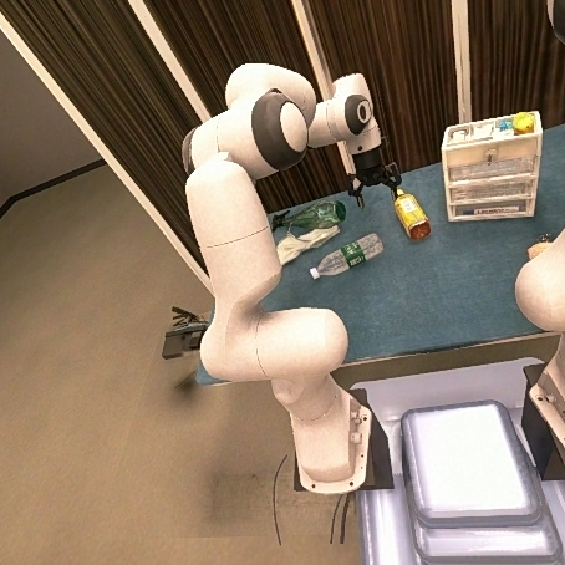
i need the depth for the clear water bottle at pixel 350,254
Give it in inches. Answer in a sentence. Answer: Measured from the camera, the clear water bottle at pixel 350,254 is 43.1 inches away.
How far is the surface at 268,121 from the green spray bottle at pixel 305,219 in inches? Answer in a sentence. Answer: The vector from the surface at 268,121 to the green spray bottle at pixel 305,219 has a length of 30.7 inches.
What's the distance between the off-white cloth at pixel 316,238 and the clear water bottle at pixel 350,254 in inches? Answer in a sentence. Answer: From the off-white cloth at pixel 316,238 to the clear water bottle at pixel 350,254 it is 7.3 inches.
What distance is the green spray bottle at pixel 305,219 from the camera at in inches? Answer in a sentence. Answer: In camera coordinates, the green spray bottle at pixel 305,219 has a depth of 50.2 inches.
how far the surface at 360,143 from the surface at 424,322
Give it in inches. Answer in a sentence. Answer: The 3D distance between the surface at 360,143 and the surface at 424,322 comes to 18.9 inches.
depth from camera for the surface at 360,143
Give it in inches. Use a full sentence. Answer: The distance from the camera to the surface at 360,143 comes out to 36.9 inches.
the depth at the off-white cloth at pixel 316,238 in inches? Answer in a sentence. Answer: The off-white cloth at pixel 316,238 appears at a camera distance of 49.0 inches.
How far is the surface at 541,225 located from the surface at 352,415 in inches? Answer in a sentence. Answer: The distance of the surface at 541,225 from the surface at 352,415 is about 28.0 inches.
